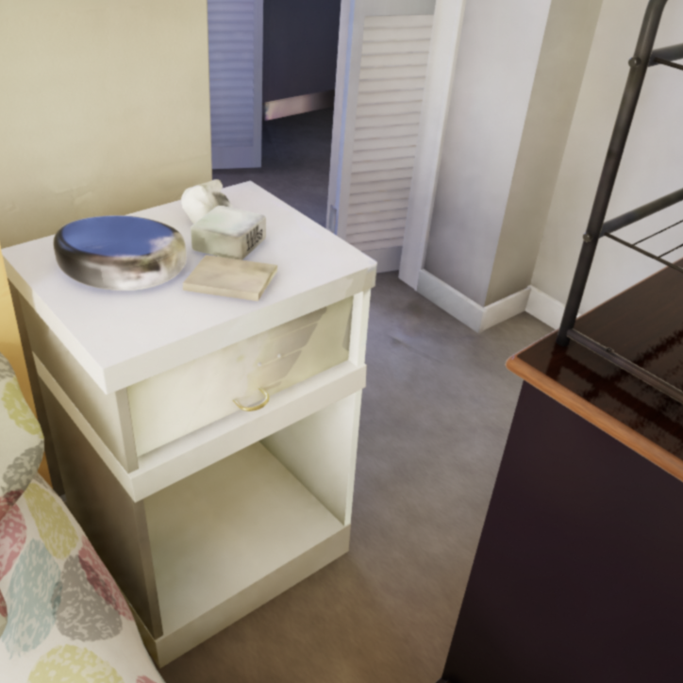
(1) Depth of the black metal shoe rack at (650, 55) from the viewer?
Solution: 0.68 m.
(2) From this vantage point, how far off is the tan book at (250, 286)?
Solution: 1.09 m.
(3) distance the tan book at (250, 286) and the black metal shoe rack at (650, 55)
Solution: 0.60 m.
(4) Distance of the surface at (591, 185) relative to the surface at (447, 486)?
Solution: 0.91 m.
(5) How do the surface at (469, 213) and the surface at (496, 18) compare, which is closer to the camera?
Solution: The surface at (496, 18).
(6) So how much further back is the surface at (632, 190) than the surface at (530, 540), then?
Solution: 0.99 m.
